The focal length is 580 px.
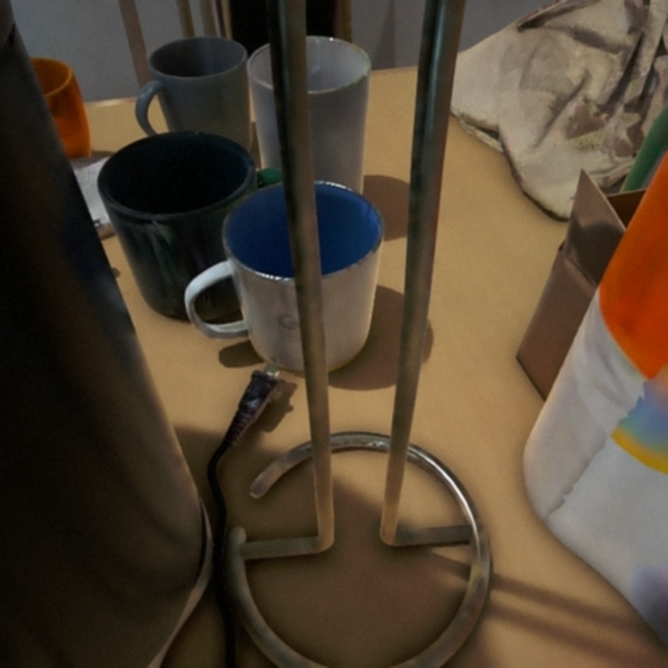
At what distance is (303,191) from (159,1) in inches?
78.66

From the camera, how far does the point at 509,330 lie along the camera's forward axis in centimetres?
40.7

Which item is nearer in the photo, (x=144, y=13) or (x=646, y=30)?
(x=646, y=30)

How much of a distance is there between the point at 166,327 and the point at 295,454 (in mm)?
146

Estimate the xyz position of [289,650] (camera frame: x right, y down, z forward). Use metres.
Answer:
(-0.020, 0.145, 0.264)

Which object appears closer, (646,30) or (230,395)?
(230,395)

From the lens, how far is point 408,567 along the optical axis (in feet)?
0.973

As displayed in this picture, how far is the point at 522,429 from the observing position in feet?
1.155

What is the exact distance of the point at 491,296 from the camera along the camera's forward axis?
42.9cm

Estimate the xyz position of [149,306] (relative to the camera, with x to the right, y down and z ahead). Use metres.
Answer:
(-0.134, -0.020, 0.418)

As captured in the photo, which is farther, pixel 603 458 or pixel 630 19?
pixel 630 19

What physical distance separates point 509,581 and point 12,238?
27.4 centimetres

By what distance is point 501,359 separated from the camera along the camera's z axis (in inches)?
15.32

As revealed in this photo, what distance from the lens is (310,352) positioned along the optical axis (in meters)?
0.179

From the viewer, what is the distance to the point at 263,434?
35.0cm

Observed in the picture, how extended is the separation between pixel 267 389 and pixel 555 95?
0.378 m

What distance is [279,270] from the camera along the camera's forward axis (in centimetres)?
41.7
